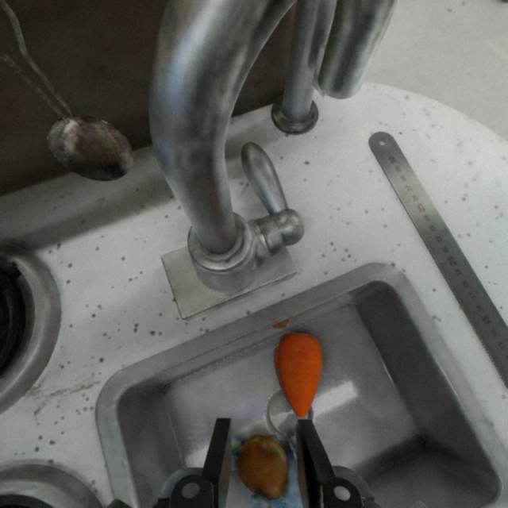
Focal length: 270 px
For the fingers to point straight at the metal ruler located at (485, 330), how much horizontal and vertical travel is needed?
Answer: Roughly 172 mm to the right and 24 mm up.
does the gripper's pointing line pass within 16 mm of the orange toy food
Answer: nope
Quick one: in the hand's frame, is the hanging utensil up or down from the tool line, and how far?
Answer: Nudge it 146 mm up.
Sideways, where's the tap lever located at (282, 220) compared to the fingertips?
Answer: Something like 14 mm to the right.
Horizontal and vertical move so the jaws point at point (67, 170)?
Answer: The offset is 167 mm to the left and 155 mm up.
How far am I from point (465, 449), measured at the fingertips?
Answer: Looks like 183 mm.
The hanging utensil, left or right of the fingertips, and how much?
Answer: I'd say 98 mm to the left.
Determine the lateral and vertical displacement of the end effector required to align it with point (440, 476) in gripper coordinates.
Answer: The in-plane displacement from the gripper axis to point (440, 476) amounts to 141 mm to the right and 90 mm down.
